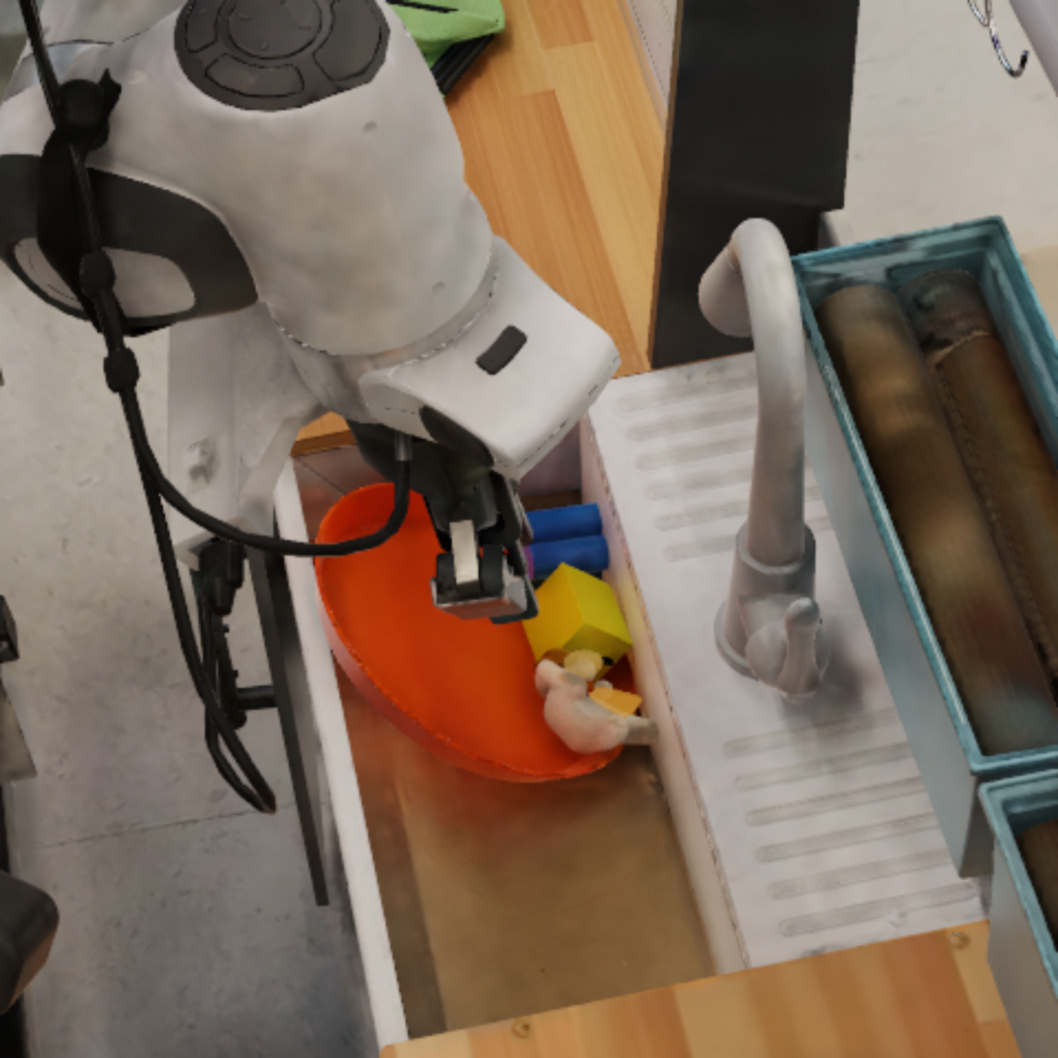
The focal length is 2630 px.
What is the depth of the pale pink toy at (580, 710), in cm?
127.9
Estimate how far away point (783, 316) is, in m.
1.058
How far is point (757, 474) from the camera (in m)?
1.111
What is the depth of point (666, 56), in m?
1.389
